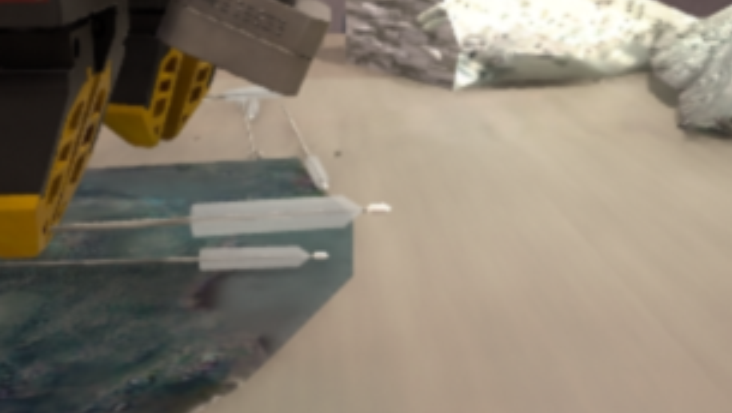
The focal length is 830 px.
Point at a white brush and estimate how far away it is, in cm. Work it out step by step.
Location: (277, 210)
Endpoints: (50, 229), (390, 207)
Span in the image = sqrt((390 - 50)^2 + (229 - 207)^2) = 341 px
Physical span ≈ 10.6 cm
Depth = focal length * physical span / span in the image = 830 * 10.6 / 341 = 25.8 cm
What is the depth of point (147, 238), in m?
0.440
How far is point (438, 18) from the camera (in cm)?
85.8
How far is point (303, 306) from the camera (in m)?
0.362
